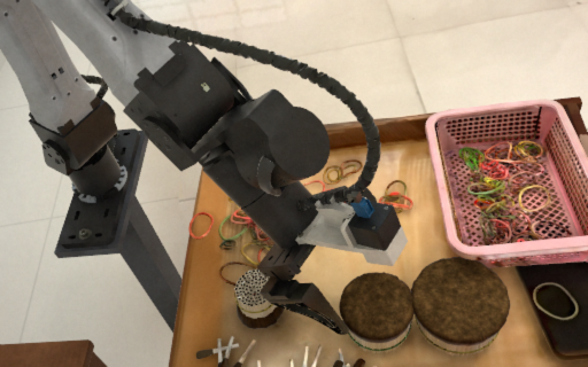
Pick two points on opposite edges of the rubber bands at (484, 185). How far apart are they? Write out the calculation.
Real size ≈ 3.8 cm
Opposite edges: (471, 184), (505, 187)
Size in pixels = √((505 − 471)² + (187 − 184)²) = 34 px
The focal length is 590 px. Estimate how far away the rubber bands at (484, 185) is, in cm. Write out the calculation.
Distance from the camera = focal length × real size ÷ size in pixels = 590 × 3.8 ÷ 34 = 65.9 cm
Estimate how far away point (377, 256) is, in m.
0.486
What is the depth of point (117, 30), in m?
0.471
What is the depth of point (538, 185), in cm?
68.4
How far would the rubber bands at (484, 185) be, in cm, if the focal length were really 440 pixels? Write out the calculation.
Distance from the camera = focal length × real size ÷ size in pixels = 440 × 3.8 ÷ 34 = 49.2 cm
